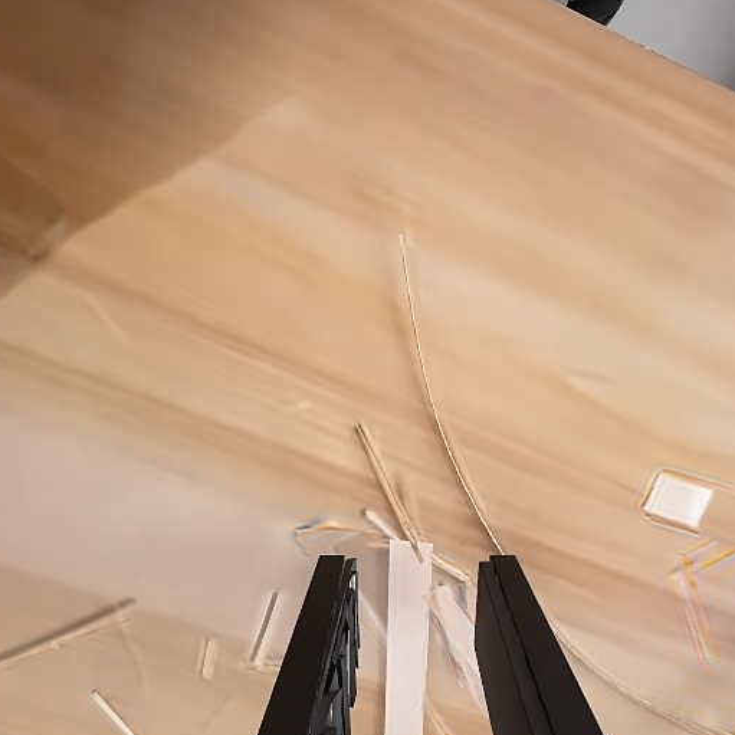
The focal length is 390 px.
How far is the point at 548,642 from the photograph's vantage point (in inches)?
2.68

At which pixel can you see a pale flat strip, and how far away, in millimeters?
[403, 728], 124 millimeters

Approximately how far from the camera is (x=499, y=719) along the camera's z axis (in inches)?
2.79

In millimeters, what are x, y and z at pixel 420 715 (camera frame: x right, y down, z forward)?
(18, 119, 123)

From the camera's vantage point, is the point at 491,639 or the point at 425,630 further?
the point at 425,630

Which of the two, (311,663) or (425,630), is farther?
(425,630)

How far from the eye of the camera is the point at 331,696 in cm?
6.1

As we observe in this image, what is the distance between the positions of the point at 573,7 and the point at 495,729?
0.881 meters

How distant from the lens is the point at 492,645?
78 millimetres

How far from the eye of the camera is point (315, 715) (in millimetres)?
59

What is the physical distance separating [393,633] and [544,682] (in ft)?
0.223

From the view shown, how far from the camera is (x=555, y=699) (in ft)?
0.188

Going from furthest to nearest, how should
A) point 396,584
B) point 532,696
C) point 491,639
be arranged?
point 396,584
point 491,639
point 532,696

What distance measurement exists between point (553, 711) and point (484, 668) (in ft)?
0.112

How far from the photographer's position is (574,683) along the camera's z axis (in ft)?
0.196

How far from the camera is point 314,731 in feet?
0.185

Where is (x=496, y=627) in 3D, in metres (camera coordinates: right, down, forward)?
(0.027, 0.054, 0.075)

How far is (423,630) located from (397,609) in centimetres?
1.1
